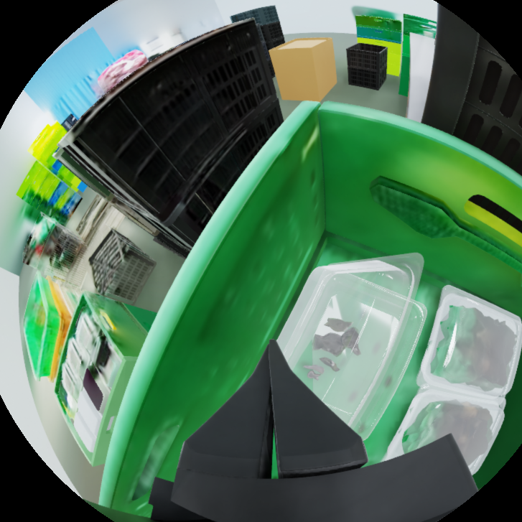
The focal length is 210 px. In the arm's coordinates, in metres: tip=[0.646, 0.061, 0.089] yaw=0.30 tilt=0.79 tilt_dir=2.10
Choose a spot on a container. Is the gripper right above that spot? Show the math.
Container: pixel (469, 345)
Going straight down, the gripper lands at: (291, 346)
Offset right in the picture ~ 0.194 m
Offset up in the picture ~ -0.030 m
Picture right, in the arm's axes = (cos(yaw), sin(yaw)) = (cos(0.30), sin(0.30)) = (0.955, 0.296)
Picture up, in the arm's axes = (-sin(yaw), cos(yaw)) = (-0.296, 0.955)
Move = offset right * picture right + offset up * picture up = 0.194 * (0.955, 0.296) + (-0.030) * (-0.296, 0.955) = (0.194, 0.029) m
New position = tip + move = (0.646, 0.061) + (0.194, 0.029) = (0.840, 0.090) m
Distance to move = sqrt(0.194**2 + 0.029**2) = 0.196 m
Lined up (within 0.02 m)? 0.196 >= 0.02, so no
